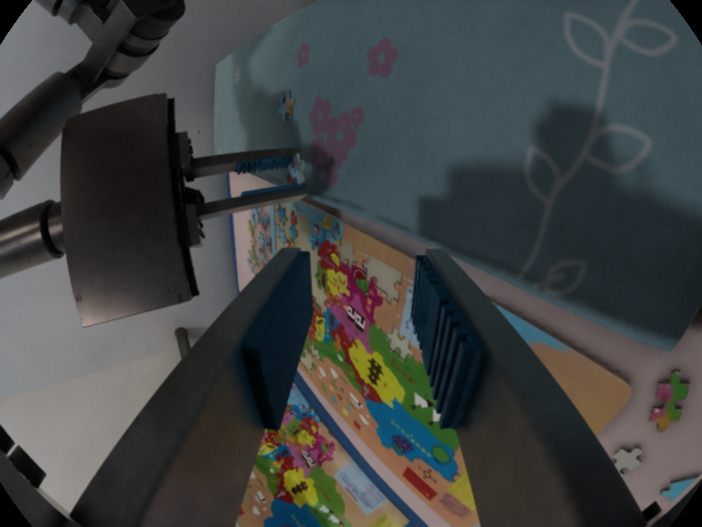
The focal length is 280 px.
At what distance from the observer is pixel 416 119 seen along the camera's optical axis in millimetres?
139

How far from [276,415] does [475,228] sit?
12.2 cm

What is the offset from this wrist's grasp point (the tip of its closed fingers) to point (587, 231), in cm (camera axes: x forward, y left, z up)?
(0.1, -9.2, 1.9)

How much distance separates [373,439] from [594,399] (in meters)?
0.291

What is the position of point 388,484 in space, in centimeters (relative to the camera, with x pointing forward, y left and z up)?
(34.0, -5.8, -33.5)

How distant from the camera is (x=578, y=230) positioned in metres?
0.090

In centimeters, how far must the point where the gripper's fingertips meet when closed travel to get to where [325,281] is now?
23.7

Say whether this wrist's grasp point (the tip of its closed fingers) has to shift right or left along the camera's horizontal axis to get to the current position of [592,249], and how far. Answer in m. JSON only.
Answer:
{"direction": "right", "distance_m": 0.095}

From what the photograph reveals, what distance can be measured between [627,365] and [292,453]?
0.558m

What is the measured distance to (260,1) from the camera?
459 millimetres

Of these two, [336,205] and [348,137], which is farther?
[336,205]

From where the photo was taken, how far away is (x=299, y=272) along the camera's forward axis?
6.8 centimetres

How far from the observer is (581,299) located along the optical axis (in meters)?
0.094

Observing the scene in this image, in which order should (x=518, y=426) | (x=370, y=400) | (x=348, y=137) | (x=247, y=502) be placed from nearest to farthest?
(x=518, y=426)
(x=348, y=137)
(x=370, y=400)
(x=247, y=502)

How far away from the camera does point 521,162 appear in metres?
0.103

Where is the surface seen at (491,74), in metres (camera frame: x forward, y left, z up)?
(0.098, -0.064, 0.085)

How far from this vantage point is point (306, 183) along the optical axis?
0.245 m

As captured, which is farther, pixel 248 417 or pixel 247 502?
pixel 247 502

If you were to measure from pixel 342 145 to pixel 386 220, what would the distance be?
0.216ft

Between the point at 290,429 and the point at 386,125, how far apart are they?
561 millimetres

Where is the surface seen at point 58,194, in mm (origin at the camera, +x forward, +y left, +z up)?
(384, 662, 156)

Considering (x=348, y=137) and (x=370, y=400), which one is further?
(x=370, y=400)

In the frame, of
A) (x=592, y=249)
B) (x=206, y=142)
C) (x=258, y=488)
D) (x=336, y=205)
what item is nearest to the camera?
(x=592, y=249)

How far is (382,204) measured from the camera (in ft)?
0.584

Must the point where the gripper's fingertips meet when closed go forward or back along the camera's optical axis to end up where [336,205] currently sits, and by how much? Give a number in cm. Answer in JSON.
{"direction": "forward", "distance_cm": 13.1}

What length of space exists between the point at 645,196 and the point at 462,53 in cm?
10.3

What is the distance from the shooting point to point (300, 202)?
1.072ft
